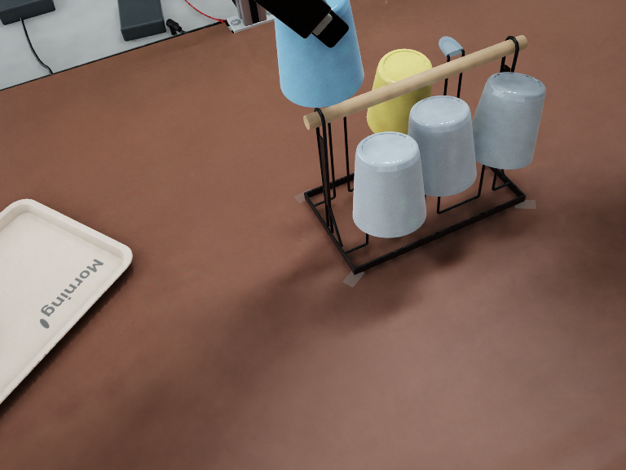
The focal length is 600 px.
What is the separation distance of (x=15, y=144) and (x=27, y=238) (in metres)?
0.205

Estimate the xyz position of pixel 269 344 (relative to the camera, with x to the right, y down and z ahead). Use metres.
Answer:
(-0.046, 0.114, 0.627)

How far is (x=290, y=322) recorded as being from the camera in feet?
2.105

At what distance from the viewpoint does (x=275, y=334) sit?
634 mm

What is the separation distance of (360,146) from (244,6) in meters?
0.537

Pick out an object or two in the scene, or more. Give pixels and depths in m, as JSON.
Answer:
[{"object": "pale grey cup", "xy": [399, 210], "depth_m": 0.567}, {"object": "black wire cup rack", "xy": [451, 70], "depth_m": 0.605}]

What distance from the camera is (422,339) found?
61.6 cm

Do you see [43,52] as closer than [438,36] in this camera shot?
No

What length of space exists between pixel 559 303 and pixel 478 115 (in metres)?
0.212

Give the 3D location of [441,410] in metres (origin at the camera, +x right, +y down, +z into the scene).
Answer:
(0.120, 0.165, 0.567)

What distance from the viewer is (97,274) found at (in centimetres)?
69.9

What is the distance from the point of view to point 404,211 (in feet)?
1.865

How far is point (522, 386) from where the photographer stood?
1.891 feet

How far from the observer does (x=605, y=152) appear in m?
0.763

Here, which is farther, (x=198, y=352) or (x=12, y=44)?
(x=12, y=44)

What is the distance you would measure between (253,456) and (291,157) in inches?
15.65

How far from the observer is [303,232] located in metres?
0.720

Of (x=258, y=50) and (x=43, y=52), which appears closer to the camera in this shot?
(x=258, y=50)
